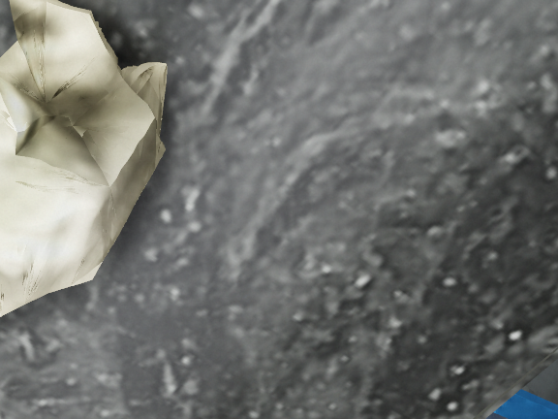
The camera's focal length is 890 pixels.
**Compute the depth of the cream crumpled paper at (15, 166) in camera coordinates.**
6.3in

**Pixel (55, 194) from pixel (183, 125), distance?**
1.6in

**If I'm looking through this camera, how far away is pixel (35, 183)?**
6.4in

**What's the range from the camera to pixel (470, 399)?**
9.4in

**What depth does the camera see pixel (55, 194) at?**
6.5in

**Please determine how far apart the cream crumpled paper at (15, 166) and pixel (217, 33) are.**
2.1in

**Is it more than 3in from the camera to pixel (217, 33)?**
yes

**Is pixel (183, 125) less than 3.9in out from the lens?**
no

